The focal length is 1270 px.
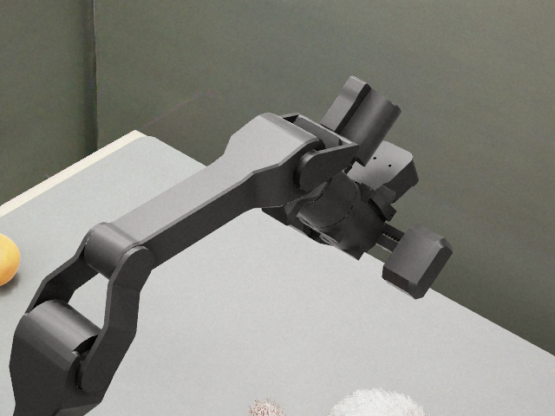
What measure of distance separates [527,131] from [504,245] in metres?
0.264

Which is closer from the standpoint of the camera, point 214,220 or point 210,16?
point 214,220

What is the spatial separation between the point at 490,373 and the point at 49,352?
26.19 inches

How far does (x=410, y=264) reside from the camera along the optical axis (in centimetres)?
117.9

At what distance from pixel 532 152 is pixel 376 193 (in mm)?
1131

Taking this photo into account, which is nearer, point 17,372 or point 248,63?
point 17,372

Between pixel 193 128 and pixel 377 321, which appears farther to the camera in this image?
pixel 193 128

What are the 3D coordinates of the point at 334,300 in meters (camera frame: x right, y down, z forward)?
(0.071, 0.116, 1.594)

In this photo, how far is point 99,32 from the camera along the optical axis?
9.652 feet

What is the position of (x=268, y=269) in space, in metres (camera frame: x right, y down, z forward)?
(-0.012, 0.079, 1.643)

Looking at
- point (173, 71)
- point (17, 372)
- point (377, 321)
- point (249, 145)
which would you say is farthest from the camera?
point (173, 71)

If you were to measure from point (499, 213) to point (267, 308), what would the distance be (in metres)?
0.917

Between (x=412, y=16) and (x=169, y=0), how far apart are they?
2.113ft

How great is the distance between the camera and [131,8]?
2.823 m

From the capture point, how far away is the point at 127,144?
6.148 feet

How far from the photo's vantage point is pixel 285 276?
1632 mm

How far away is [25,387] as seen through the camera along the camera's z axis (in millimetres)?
1012

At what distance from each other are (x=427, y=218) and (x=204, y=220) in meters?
1.517

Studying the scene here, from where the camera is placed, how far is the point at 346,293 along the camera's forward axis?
1.605 m

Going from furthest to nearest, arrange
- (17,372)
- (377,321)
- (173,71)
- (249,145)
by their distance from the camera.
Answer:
1. (173,71)
2. (377,321)
3. (249,145)
4. (17,372)

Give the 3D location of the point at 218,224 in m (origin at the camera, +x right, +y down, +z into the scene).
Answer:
(-0.049, 0.013, 1.055)

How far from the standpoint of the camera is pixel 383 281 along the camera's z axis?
1625mm

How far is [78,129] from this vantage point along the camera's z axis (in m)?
3.094
